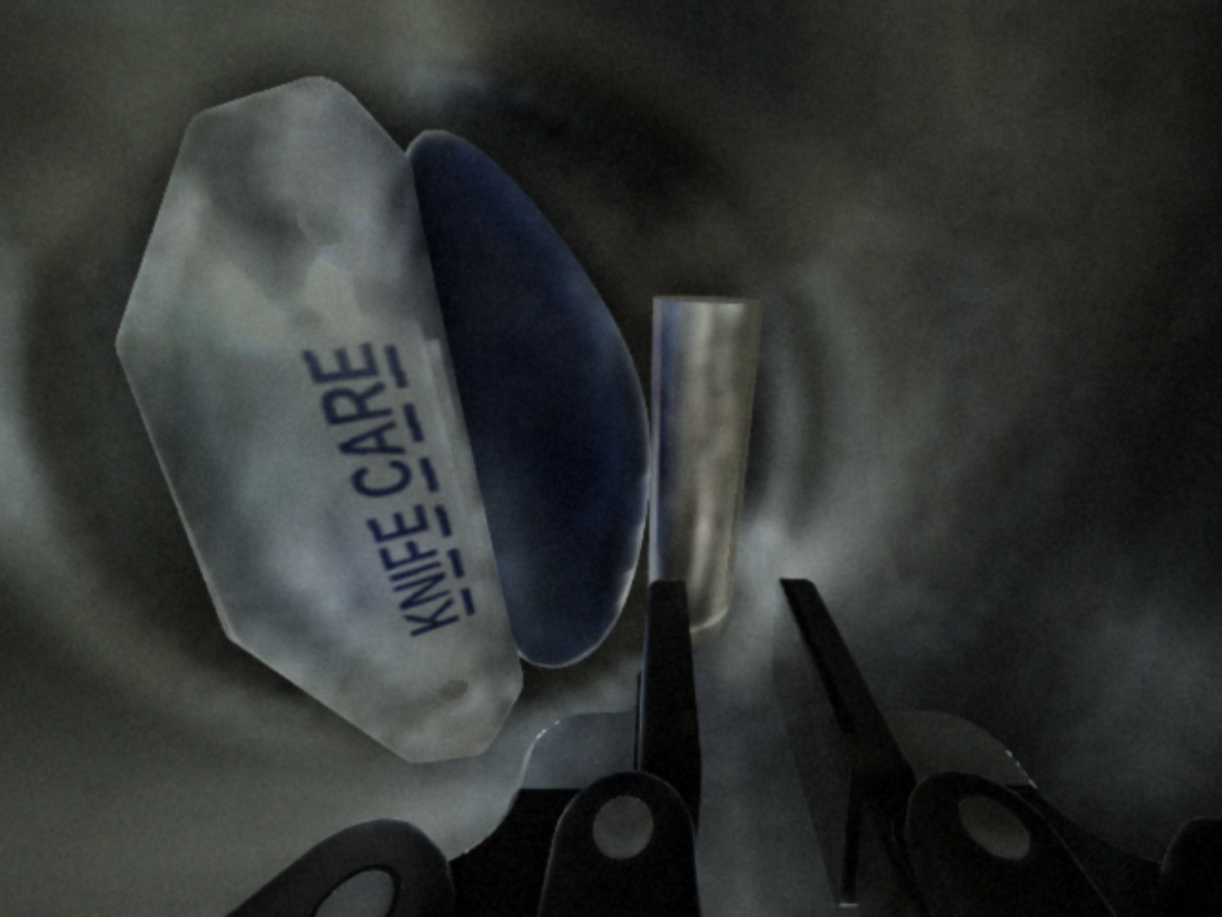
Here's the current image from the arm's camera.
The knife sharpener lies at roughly 0.08 m from the camera.
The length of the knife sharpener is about 0.11 m.
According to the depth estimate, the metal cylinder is 0.10 m from the camera.
